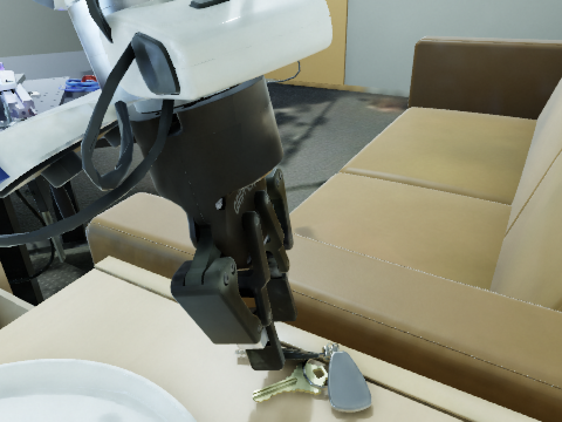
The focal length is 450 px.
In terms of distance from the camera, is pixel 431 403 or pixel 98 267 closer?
pixel 431 403

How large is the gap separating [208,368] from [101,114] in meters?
0.211

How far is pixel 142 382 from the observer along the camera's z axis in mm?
276

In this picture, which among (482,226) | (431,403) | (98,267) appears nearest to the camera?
(431,403)

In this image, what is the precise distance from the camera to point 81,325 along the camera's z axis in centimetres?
35.2

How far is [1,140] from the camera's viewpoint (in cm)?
19.2

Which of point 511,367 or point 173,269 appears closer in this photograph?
point 511,367

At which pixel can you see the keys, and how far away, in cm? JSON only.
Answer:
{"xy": [341, 383], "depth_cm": 29.0}

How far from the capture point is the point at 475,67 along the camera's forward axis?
1.744 metres

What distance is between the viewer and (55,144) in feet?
0.689

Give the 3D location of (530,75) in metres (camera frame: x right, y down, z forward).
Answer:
(0.898, -0.487, 1.669)

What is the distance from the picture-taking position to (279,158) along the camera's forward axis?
0.240m

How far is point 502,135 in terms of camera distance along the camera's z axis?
1517 mm

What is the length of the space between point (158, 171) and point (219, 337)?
0.093 meters

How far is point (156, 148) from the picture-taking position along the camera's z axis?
0.183 meters

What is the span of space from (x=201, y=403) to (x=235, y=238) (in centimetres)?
12.2

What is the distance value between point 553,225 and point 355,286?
0.338 m

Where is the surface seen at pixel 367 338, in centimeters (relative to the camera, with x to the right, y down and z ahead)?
(7.8, 11.6, 41.6)
